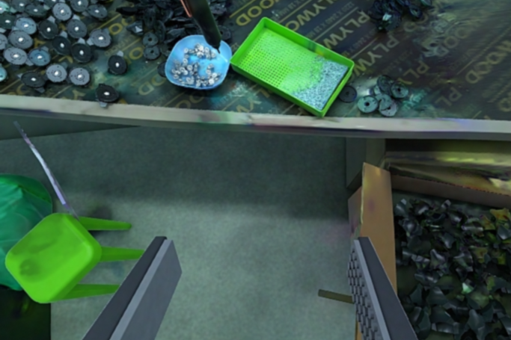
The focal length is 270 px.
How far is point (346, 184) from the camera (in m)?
1.32
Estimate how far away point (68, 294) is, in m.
0.90
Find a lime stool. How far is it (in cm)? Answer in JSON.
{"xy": [60, 252], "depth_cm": 85.8}
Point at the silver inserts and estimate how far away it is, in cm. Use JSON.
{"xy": [180, 69], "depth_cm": 65.0}
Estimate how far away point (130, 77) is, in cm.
66.0
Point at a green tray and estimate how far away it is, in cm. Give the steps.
Location: (287, 47)
Edge pixels: (245, 39), (340, 91)
Size in the image = √((340 − 245)² + (91 − 39)²) = 108 px
Actual size ≈ 25.6 cm
Distance from the camera = focal length × actual size ÷ size in the image = 270 × 25.6 ÷ 108 = 64.0 cm
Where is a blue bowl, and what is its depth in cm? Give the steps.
Location: (178, 51)
Edge pixels: (169, 54), (227, 70)
Size in the image = √((227 − 169)² + (70 − 54)²) = 60 px
Actual size ≈ 13.6 cm
Distance from the camera = focal length × actual size ÷ size in the image = 270 × 13.6 ÷ 60 = 61.2 cm
